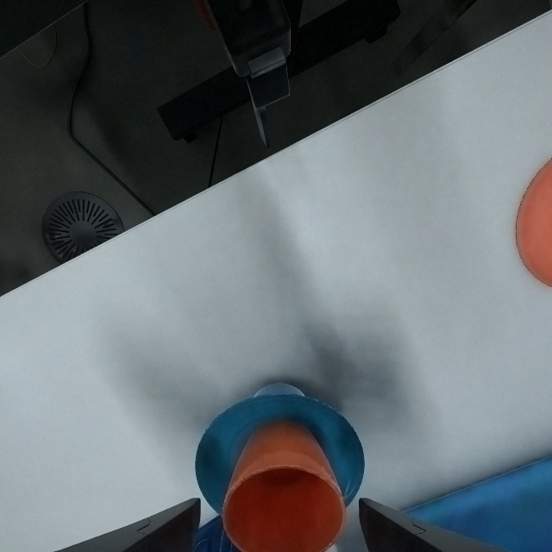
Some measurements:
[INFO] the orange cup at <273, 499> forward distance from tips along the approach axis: 0.03 m
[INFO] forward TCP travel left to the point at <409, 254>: 0.05 m
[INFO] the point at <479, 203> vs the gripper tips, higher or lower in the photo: Higher
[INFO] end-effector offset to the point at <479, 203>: Right 0.12 m, up 0.16 m, forward 0.04 m
